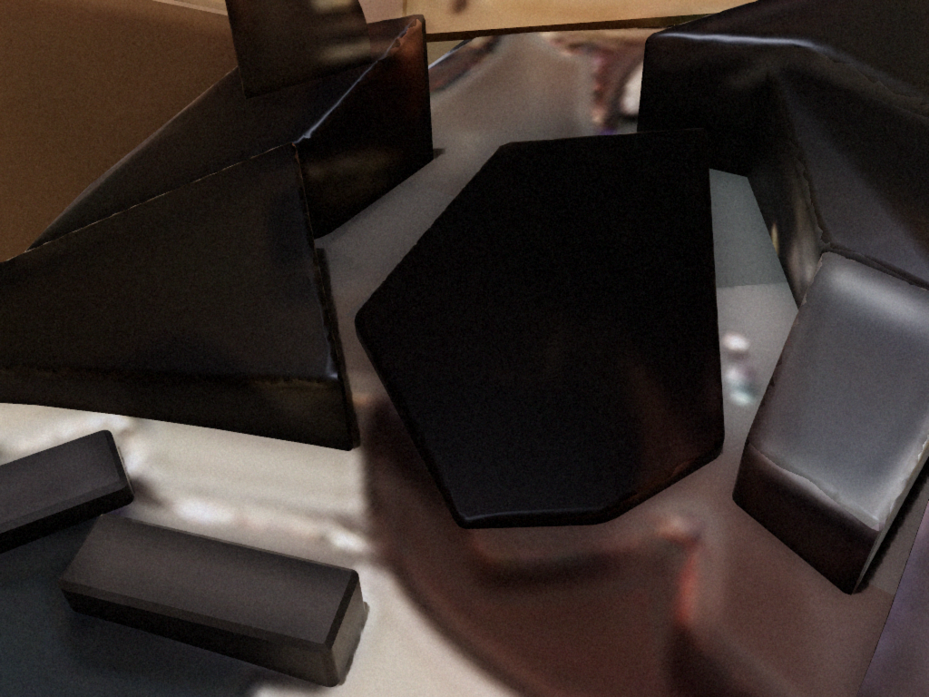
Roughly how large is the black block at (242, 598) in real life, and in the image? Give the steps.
Physical size ≈ 4.4 cm
Endpoints: (77, 549), (357, 633)
Size in the image = √((357 − 77)² + (633 − 549)²) = 292 px
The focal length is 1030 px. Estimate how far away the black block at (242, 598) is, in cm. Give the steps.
Distance from the camera = focal length × physical size / size in the image = 1030 × 4.4 / 292 = 15.5 cm
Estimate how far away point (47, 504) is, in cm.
16.3
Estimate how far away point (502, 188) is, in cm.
20.9
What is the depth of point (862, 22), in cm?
20.8
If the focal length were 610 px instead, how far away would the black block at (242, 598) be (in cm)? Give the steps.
Distance from the camera = focal length × physical size / size in the image = 610 × 4.4 / 292 = 9.2 cm
